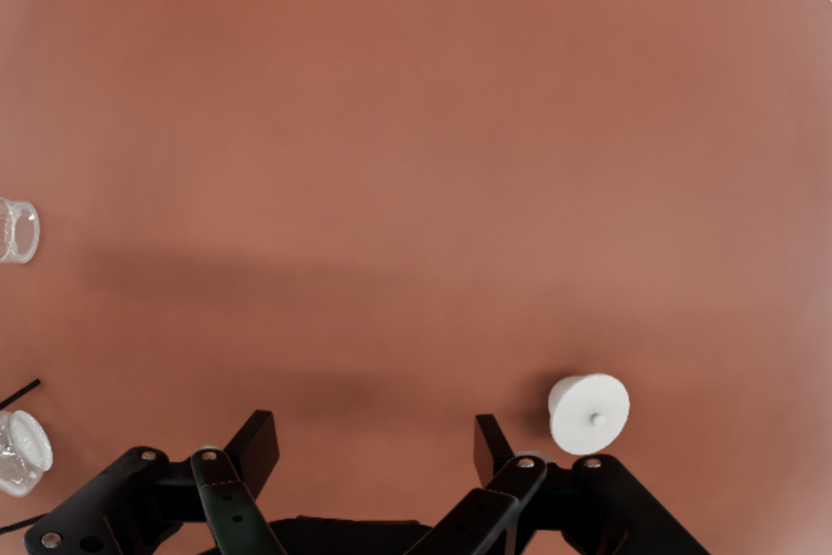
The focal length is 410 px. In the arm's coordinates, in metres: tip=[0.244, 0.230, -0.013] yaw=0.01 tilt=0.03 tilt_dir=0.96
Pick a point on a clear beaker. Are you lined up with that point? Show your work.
Clear beaker: pixel (15, 224)
Going straight down, the gripper lands at: (382, 371)
Error right in the image: about -0.279 m
Error up in the image: about 0.089 m
Image right, in the arm's axes = (cos(yaw), sin(yaw)) = (cos(0.01), sin(0.01)) = (1.000, 0.010)
Image up, in the arm's axes = (-sin(yaw), cos(yaw)) = (-0.010, 1.000)
Move = error right * image right + error up * image up = -0.279 * (1.000, 0.010) + 0.089 * (-0.010, 1.000) = (-0.280, 0.086) m
Target = tip + move = (0.244, 0.230) + (-0.280, 0.086) = (-0.036, 0.316) m
Length of the move = sqrt((-0.280)^2 + 0.086^2) = 0.293 m
Lined up (within 0.02 m)? 0.293 >= 0.02, so no
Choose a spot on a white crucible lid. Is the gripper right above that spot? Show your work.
White crucible lid: pixel (584, 412)
Going straight down, the gripper lands at: (382, 371)
Error right in the image: about 0.113 m
Error up in the image: about -0.019 m
Image right, in the arm's axes = (cos(yaw), sin(yaw)) = (cos(0.01), sin(0.01)) = (1.000, 0.010)
Image up, in the arm's axes = (-sin(yaw), cos(yaw)) = (-0.010, 1.000)
Move = error right * image right + error up * image up = 0.113 * (1.000, 0.010) + (-0.019) * (-0.010, 1.000) = (0.113, -0.018) m
Target = tip + move = (0.244, 0.230) + (0.113, -0.018) = (0.357, 0.212) m
Length of the move = sqrt(0.113^2 + (-0.018)^2) = 0.114 m
Lined up (within 0.02 m)? 0.114 >= 0.02, so no
